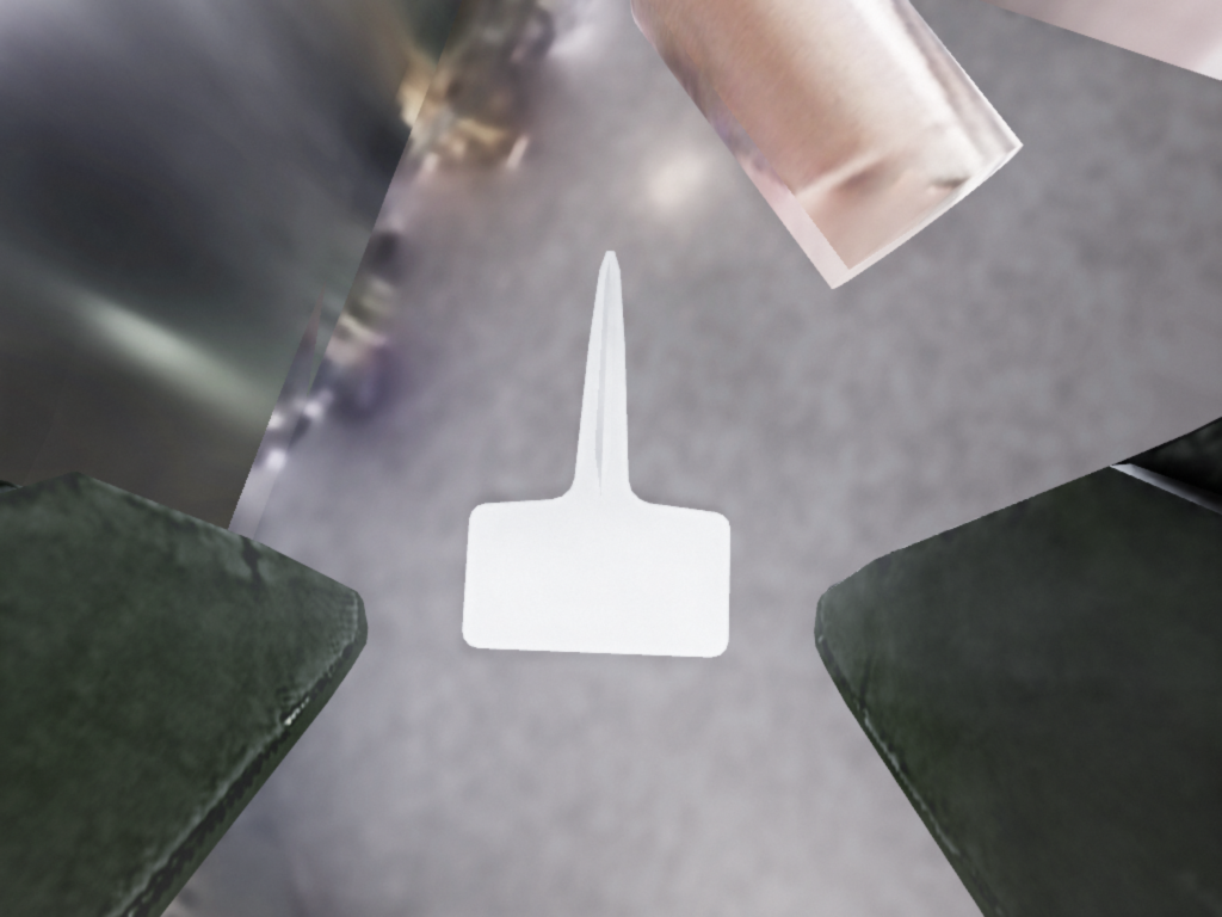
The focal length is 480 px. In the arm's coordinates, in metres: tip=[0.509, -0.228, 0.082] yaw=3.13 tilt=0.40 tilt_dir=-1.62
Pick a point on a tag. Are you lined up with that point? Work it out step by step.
Tag: pixel (573, 558)
Spot straight below the gripper: (588, 565)
Offset right in the image ~ -0.004 m
Offset up in the image ~ 0.002 m
Image right, in the arm's axes = (cos(yaw), sin(yaw)) = (cos(3.13), sin(3.13)) = (-1.000, 0.012)
Image up, in the arm's axes = (-sin(yaw), cos(yaw)) = (-0.012, -1.000)
Move = offset right * image right + offset up * image up = -0.004 * (-1.000, 0.012) + 0.002 * (-0.012, -1.000) = (0.004, -0.002) m
Goal = tip + move = (0.509, -0.228) + (0.004, -0.002) = (0.513, -0.230) m
Distance to move = sqrt(0.004**2 + (-0.002)**2) = 0.004 m
Lined up (within 0.02 m)? 0.004 < 0.02, so yes
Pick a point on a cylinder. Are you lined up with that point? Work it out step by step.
Cylinder: pixel (892, 106)
Spot straight below the gripper: (588, 565)
Offset right in the image ~ 0.056 m
Offset up in the image ~ 0.086 m
Image right, in the arm's axes = (cos(yaw), sin(yaw)) = (cos(3.13), sin(3.13)) = (-1.000, 0.012)
Image up, in the arm's axes = (-sin(yaw), cos(yaw)) = (-0.012, -1.000)
Move = offset right * image right + offset up * image up = 0.056 * (-1.000, 0.012) + 0.086 * (-0.012, -1.000) = (-0.057, -0.085) m
Goal = tip + move = (0.509, -0.228) + (-0.057, -0.085) = (0.452, -0.313) m
Distance to move = sqrt((-0.057)**2 + (-0.085)**2) = 0.102 m
Lined up (within 0.02 m)? 0.102 >= 0.02, so no
